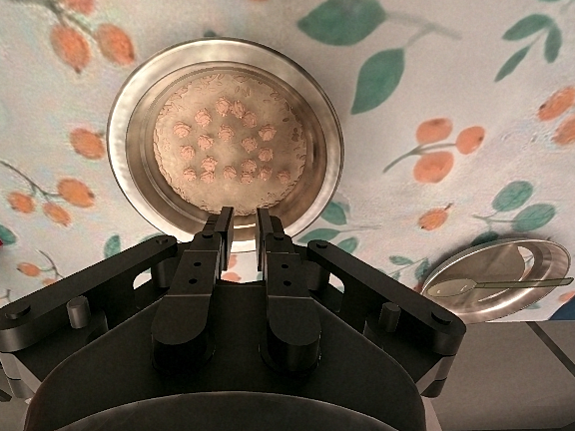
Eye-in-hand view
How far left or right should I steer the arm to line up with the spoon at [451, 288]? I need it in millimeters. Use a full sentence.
To be in line with the spoon at [451, 288], the fingertips should slide 220 millimeters right.
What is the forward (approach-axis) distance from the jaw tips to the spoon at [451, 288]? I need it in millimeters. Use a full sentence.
The axial distance from the jaws to the spoon at [451, 288] is 82 millimeters.
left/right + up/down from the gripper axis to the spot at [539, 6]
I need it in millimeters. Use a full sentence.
The alignment correction needed for the spot at [539, 6] in the gripper frame is 163 millimeters right and 119 millimeters up.
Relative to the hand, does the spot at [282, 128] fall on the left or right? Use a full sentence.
To line up with the spot at [282, 128], the gripper must shift right.
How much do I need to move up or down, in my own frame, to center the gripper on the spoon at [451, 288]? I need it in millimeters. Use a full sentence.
Looking through the wrist camera, the vertical separation between the gripper's forward line and the spoon at [451, 288] is 116 millimeters down.
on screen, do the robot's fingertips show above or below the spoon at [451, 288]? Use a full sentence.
In the image, the robot's fingertips are above the spoon at [451, 288].
